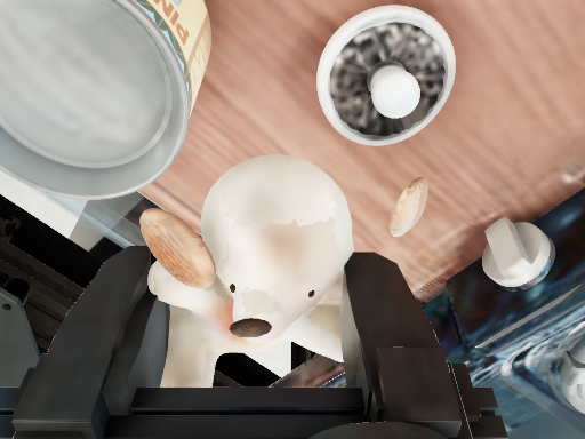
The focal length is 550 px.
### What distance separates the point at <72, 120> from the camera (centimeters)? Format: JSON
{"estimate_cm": 16.0}

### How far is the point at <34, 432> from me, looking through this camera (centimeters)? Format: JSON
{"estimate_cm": 9.7}

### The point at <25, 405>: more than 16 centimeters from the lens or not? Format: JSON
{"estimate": false}

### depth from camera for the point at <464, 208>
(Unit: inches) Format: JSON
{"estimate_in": 9.4}

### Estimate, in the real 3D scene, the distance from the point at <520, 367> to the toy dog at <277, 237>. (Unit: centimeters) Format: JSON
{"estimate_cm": 17.1}

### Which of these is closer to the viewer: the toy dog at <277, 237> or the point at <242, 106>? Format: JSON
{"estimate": "toy dog at <277, 237>"}

